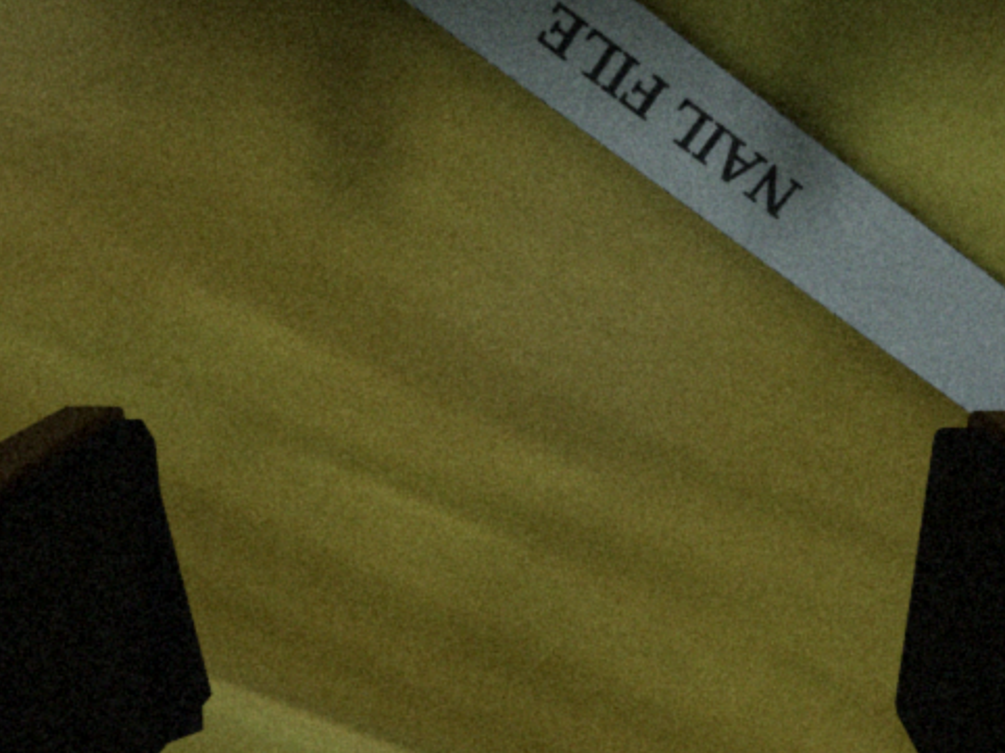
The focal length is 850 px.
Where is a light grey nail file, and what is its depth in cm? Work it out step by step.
Pixel: (743, 147)
Edge pixels: (616, 156), (696, 47)
Size in pixels = sqrt((696 - 616)^2 + (156 - 47)^2) = 135 px
True size ≈ 1.9 cm
Depth = focal length * true size / size in pixels = 850 * 1.9 / 135 = 12.0 cm
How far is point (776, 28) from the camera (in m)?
0.126
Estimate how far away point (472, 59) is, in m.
0.129
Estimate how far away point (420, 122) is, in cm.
13.3
